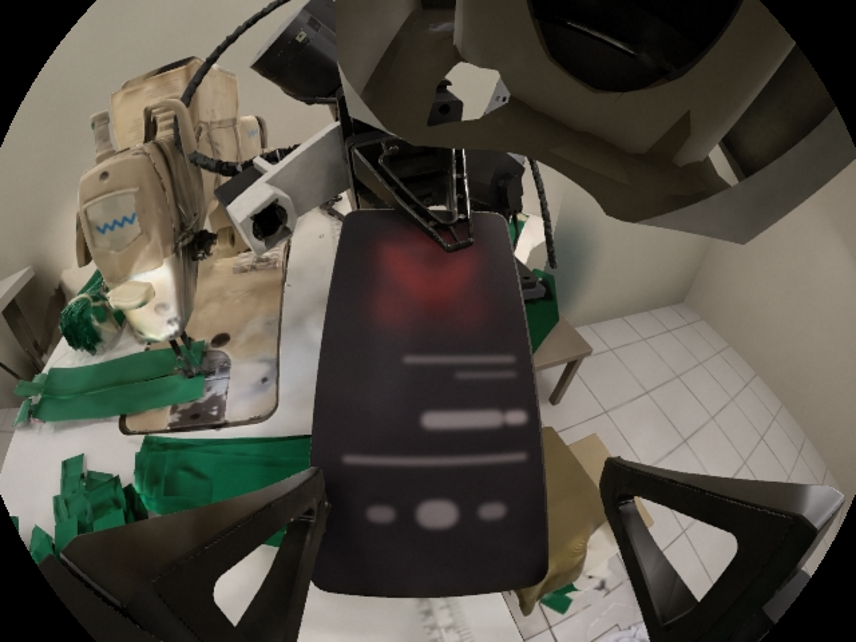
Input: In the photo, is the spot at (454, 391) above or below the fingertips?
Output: Above
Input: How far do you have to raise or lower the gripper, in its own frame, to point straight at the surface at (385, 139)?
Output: Up by 0.135m
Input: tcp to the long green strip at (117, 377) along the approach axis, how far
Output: About 0.135m
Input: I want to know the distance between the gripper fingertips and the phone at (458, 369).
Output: About 0.042m
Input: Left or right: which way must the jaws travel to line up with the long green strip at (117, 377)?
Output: Left
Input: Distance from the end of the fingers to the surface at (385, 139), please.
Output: About 0.161m
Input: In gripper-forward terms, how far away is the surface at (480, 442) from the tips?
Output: About 0.014m
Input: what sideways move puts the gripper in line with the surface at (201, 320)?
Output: Left by 0.294m
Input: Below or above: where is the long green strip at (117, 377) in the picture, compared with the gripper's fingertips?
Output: Above
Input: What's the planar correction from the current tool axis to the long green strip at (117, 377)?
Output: Left by 0.357m, then down by 0.034m
